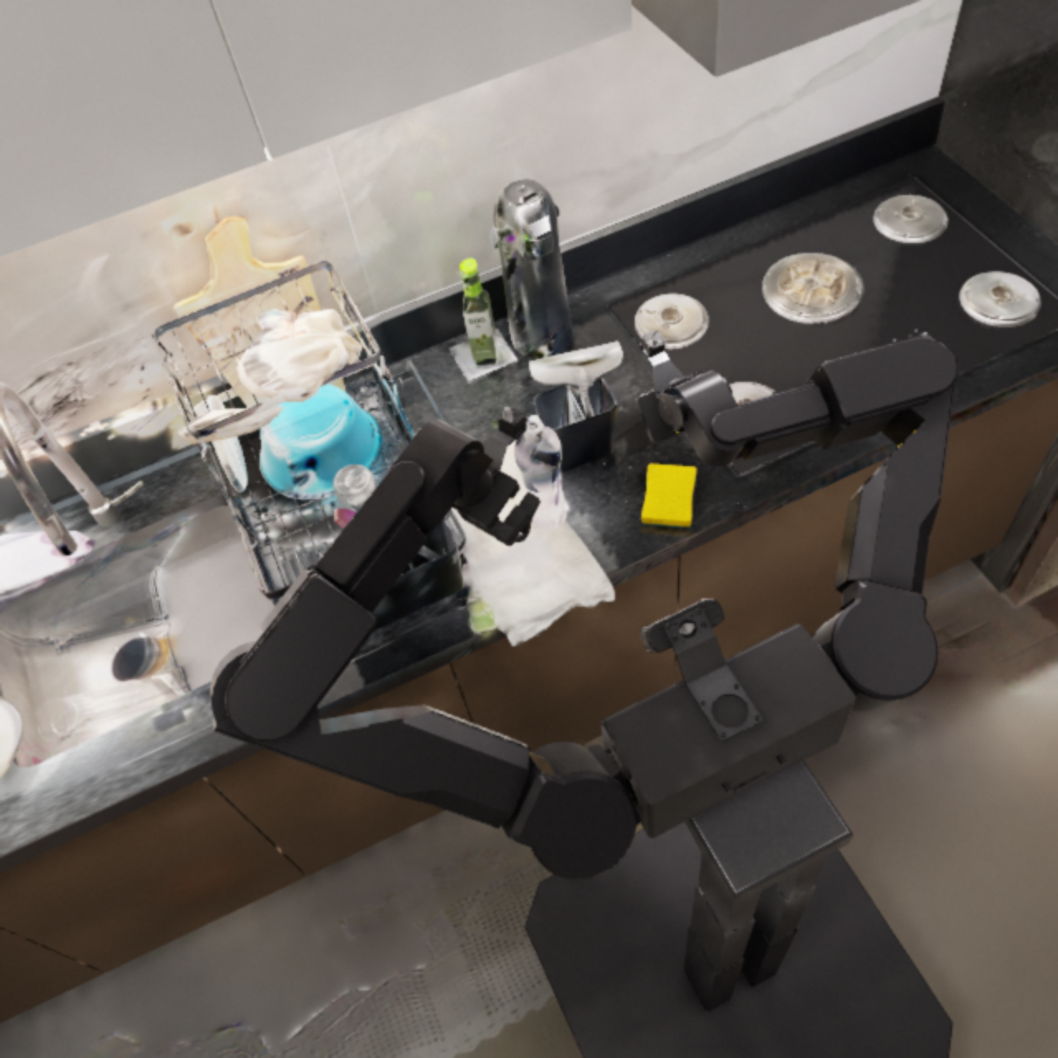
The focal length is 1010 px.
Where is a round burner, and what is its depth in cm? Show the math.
Position in the image: (991, 295)
Endpoints: (960, 299), (1039, 299)
Span in the image = 1039 - 960 = 79 px
Actual span ≈ 13.1 cm
Depth = focal length · actual span / span in the image = 1010 · 13.1 / 79 = 167.5 cm
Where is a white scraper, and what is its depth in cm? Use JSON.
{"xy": [586, 376], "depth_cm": 161.0}
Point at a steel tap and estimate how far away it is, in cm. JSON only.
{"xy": [43, 509], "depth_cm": 136.8}
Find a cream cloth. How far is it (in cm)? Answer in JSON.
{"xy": [313, 349], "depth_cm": 143.4}
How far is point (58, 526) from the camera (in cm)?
139.3
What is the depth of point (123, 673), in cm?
169.4
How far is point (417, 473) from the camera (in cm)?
105.3
